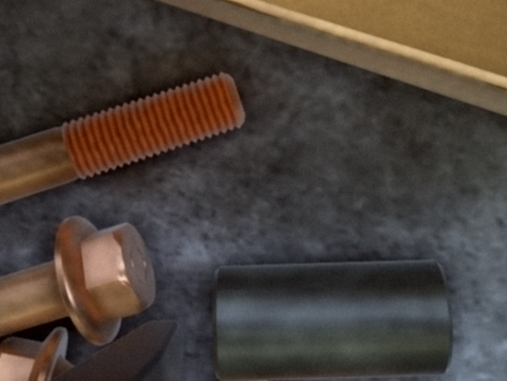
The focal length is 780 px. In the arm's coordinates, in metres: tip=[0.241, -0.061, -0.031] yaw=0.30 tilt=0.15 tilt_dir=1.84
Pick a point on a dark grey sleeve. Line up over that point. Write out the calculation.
Dark grey sleeve: at (386, 335)
Where the gripper would land: (342, 336)
Gap right in the picture: about 0.006 m
Gap up in the picture: about 0.000 m
Picture right, in the arm's axes = (cos(yaw), sin(yaw)) = (cos(0.30), sin(0.30)) = (0.955, 0.296)
Picture up, in the arm's axes = (-sin(yaw), cos(yaw)) = (-0.296, 0.955)
Move = gap right * picture right + gap up * picture up = 0.006 * (0.955, 0.296) + 0.000 * (-0.296, 0.955) = (0.006, 0.002) m
Goal = tip + move = (0.241, -0.061) + (0.006, 0.002) = (0.247, -0.059) m
Distance to move = sqrt(0.006^2 + 0.002^2) = 0.006 m
Already lined up (within 0.02 m)? 0.006 < 0.02, so yes
